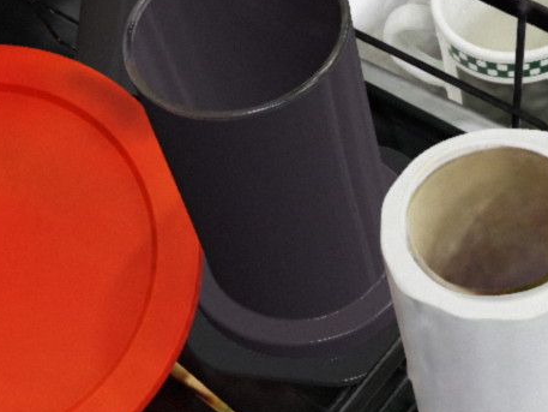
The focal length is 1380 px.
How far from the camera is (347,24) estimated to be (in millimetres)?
378

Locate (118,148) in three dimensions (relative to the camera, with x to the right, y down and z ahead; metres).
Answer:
(-0.053, -0.020, 0.483)

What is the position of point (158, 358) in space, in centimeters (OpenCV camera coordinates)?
(-3.8, 5.0, 45.5)

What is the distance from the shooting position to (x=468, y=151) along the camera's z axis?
312mm

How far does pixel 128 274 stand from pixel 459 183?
0.177 m

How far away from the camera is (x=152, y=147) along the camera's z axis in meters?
0.478

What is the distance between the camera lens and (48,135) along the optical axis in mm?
488

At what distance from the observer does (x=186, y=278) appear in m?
0.462

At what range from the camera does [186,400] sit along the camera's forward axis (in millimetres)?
502

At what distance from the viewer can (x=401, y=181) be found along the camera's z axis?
30.8 cm

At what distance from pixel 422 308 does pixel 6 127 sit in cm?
24.0

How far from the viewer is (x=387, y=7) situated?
2.567 ft
